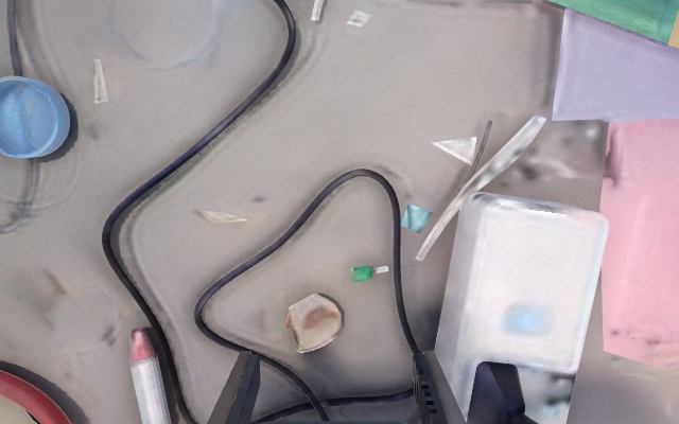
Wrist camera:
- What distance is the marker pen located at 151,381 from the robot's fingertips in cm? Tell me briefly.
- 9.6 cm away.
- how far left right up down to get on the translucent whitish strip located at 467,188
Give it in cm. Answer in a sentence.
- Jog 5.7 cm to the right and 5.2 cm up.
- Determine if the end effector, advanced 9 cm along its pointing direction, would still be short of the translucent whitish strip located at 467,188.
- No
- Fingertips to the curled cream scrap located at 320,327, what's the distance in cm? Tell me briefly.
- About 4.8 cm straight-line.
